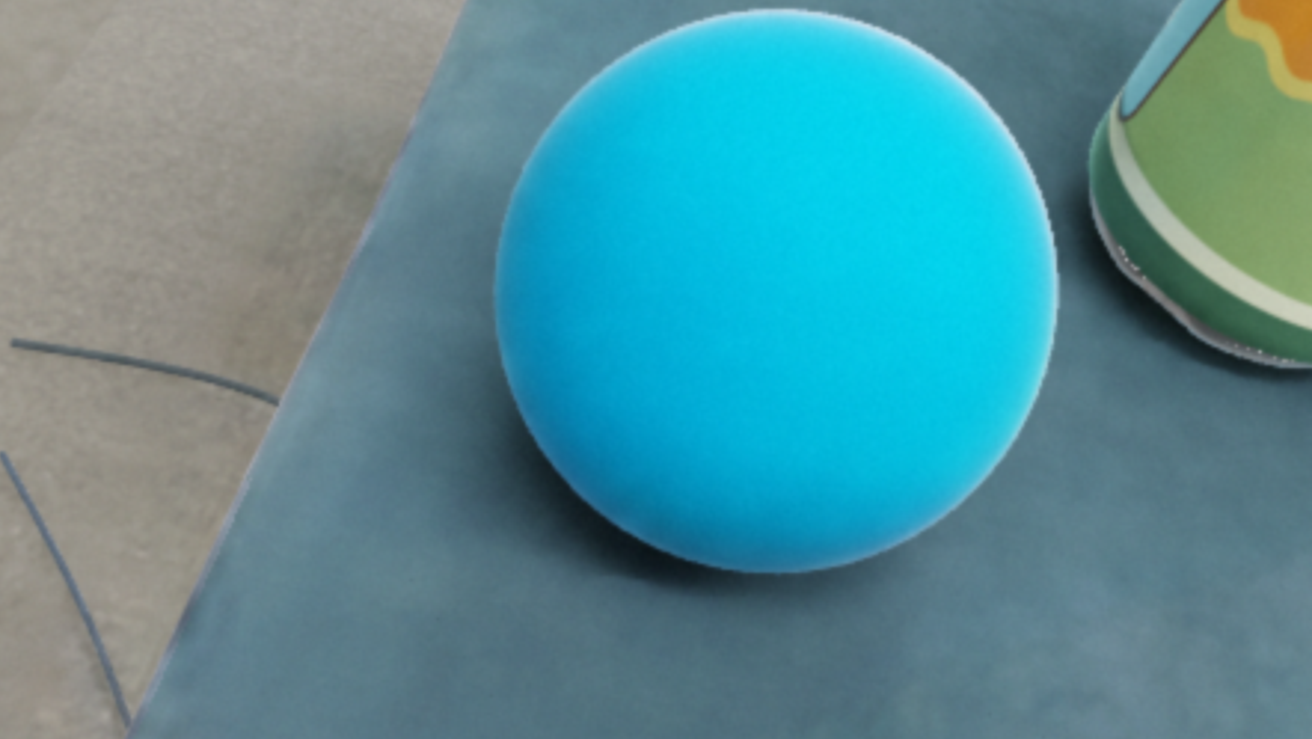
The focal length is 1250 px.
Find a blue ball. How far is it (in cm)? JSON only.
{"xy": [868, 313], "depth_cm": 11.5}
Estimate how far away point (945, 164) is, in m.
0.119
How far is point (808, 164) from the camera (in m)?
0.115
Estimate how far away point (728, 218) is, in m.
0.115
